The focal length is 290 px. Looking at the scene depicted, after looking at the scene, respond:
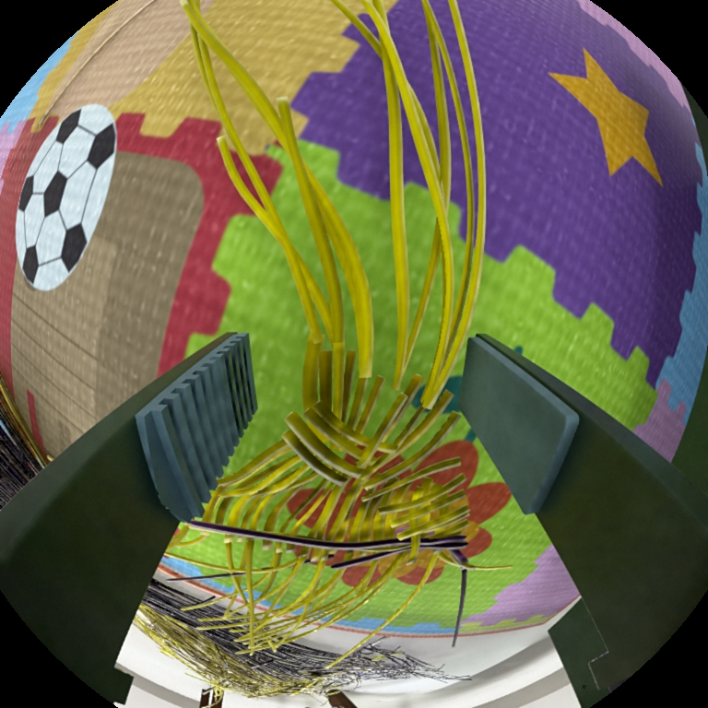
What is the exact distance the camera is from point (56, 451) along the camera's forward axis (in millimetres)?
149

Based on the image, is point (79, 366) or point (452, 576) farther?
point (452, 576)

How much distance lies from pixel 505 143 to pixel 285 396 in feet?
0.55

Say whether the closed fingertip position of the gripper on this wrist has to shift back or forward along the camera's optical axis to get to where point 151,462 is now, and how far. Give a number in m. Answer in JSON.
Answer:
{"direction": "back", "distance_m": 0.047}

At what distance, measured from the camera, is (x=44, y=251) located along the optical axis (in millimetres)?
111

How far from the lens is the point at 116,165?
10.3cm

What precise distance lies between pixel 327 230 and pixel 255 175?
0.03m

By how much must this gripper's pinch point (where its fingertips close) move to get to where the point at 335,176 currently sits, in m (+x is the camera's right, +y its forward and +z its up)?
(-0.009, 0.029, 0.082)

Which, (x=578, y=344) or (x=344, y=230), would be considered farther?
(x=578, y=344)

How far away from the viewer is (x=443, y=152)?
6.6cm

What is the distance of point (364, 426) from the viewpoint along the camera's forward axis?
83 millimetres

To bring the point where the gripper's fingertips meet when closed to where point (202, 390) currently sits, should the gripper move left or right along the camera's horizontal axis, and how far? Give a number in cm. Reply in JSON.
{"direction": "left", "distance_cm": 3.0}

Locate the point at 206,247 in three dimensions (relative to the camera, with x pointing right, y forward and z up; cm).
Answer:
(-6.8, 11.7, 4.9)

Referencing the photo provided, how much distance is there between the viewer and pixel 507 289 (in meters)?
0.12

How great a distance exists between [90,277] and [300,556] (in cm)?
18.3

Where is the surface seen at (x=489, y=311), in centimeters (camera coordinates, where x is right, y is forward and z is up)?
(6.3, 12.5, 2.0)

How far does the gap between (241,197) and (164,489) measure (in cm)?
12.1

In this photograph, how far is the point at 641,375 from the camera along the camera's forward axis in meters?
0.13

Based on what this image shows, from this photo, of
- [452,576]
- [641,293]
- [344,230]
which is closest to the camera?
[344,230]

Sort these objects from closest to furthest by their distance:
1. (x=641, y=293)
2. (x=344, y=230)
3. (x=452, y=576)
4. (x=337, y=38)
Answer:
(x=344, y=230) → (x=337, y=38) → (x=641, y=293) → (x=452, y=576)

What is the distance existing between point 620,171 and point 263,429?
26.4 cm

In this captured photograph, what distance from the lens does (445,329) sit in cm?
7.4

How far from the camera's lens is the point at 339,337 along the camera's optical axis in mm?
75

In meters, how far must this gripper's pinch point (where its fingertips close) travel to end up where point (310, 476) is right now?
0.04

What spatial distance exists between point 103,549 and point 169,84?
20.6 cm

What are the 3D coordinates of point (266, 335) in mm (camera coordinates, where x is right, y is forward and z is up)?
(-39, 128, 8)

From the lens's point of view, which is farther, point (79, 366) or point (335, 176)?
point (79, 366)
